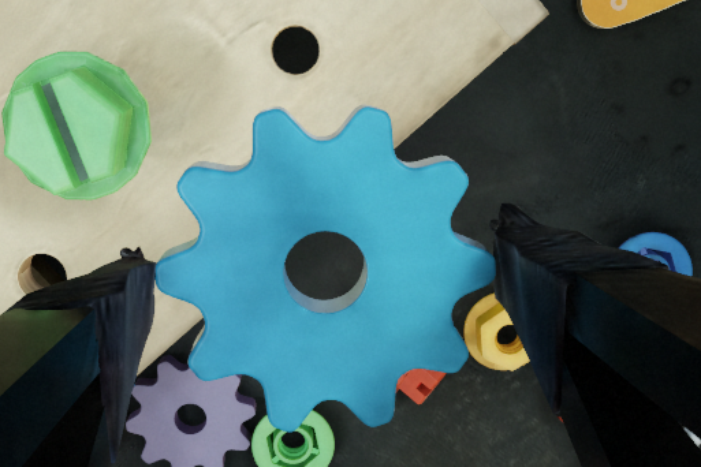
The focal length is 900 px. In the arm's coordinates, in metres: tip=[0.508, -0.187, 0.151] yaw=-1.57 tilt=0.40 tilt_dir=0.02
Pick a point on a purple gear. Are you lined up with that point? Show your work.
Purple gear: pixel (202, 440)
Going straight down, the gripper lands at: (315, 176)
Offset right in the picture: about -0.052 m
Offset up in the picture: about -0.125 m
Picture right, in the arm's axes = (cos(yaw), sin(yaw)) = (cos(-1.57), sin(-1.57)) = (0.001, -1.000)
Picture up, in the arm's axes = (-sin(yaw), cos(yaw)) = (1.000, 0.001)
Move = offset right * picture right + offset up * picture up = -0.052 * (0.001, -1.000) + (-0.125) * (1.000, 0.001) = (-0.125, 0.052) m
New position = tip + move = (0.508, -0.187) + (-0.125, 0.052) = (0.383, -0.135) m
Distance to move = sqrt((-0.125)^2 + 0.052^2) = 0.135 m
Lined up (within 0.02 m)? 0.135 >= 0.02, so no
